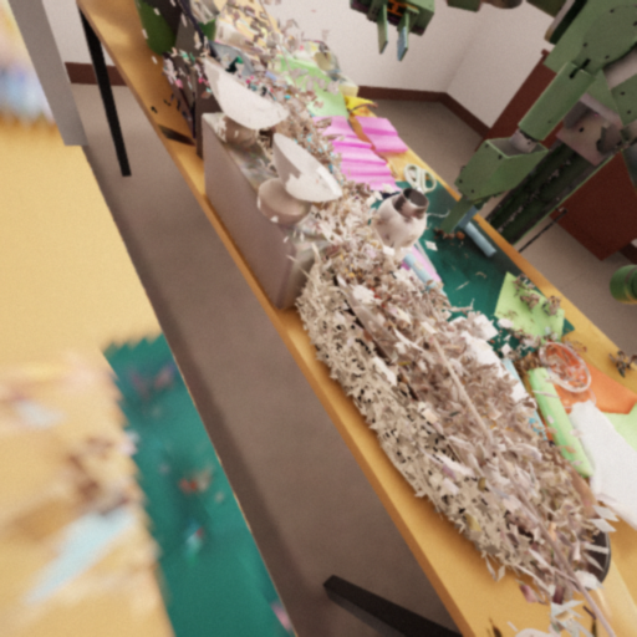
[request] As seen in the photo, which lies farther from the camera: the pale green handled scissors seen at (421,179) or point (467,541)?
[reply] the pale green handled scissors seen at (421,179)
[request] Need depth of point (613,14) from the camera. Use cm.
[reply] 34.6 centimetres
[request] Is point (524,622) more in the foreground than point (167,241)?
[reply] yes
[request] Now find how far point (524,622) is from the pale green handled scissors seen at (421,179). Use cm.
[reply] 75.1 centimetres
[request] What's the camera depth reading for point (428,438) (cm)?
[reply] 27.7 centimetres
[request] Estimate the distance between the camera and point (596,636). Use cm.
[reply] 31.2 centimetres
[request] How far is point (478,406) from where the picture was taken (cm)?
[reply] 27.8 centimetres
